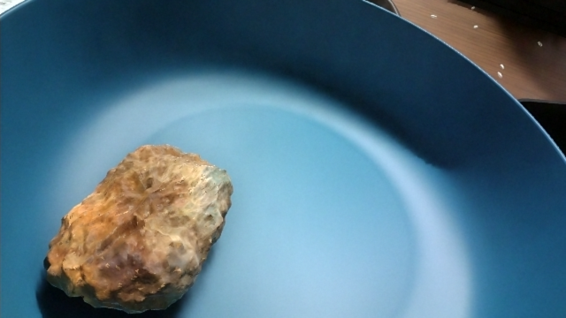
What's the range from the camera to the surface at (212, 261)? 143 mm.
How much farther into the scene does the surface at (80, 107) lie than the surface at (220, 287)? 22 mm.
Checking: how far is the surface at (80, 107) from the brown food scrap seen at (155, 192)? 58 mm.
Find the distance between the brown food scrap seen at (155, 192) and the camera. 128 mm.
In terms of distance from the camera, does the surface at (539, 143) exceed the surface at (165, 65)? No.
how far away is the surface at (469, 217) from the camera in this shot 176 mm.
